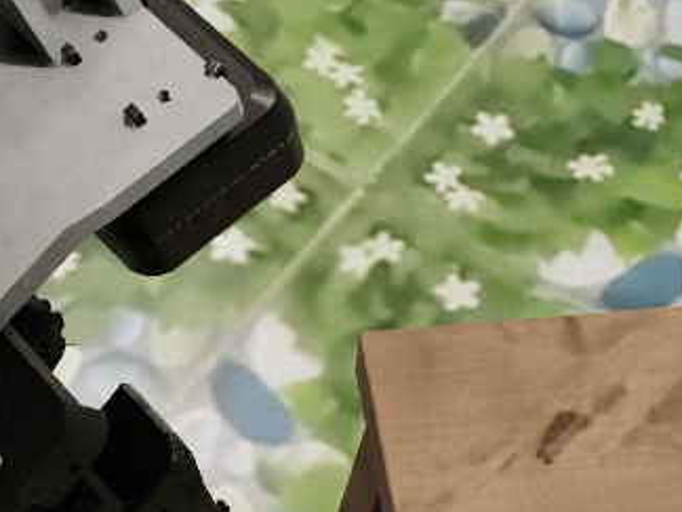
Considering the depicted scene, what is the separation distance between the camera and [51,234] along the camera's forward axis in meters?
0.338

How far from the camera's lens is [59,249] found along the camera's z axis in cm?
34.0

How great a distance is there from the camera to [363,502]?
2.583ft

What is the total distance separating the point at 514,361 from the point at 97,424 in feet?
1.313

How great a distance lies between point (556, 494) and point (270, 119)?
0.368 metres

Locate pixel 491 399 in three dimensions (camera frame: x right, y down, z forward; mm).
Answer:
(56, 53, 720)

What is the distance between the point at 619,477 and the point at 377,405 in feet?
0.301

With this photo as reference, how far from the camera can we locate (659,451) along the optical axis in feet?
2.328

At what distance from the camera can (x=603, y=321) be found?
746 mm

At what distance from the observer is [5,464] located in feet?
1.123

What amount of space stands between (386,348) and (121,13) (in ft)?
1.258

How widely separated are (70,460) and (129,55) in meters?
0.074

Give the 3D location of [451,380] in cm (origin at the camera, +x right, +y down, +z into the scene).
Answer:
(4.1, 4.6, 72.5)

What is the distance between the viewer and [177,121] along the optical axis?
0.346m

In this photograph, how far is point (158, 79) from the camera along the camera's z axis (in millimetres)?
351

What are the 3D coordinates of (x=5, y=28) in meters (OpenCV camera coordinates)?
(-0.062, -0.042, 0.364)

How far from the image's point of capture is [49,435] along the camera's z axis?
339 millimetres

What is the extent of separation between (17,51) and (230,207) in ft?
0.158
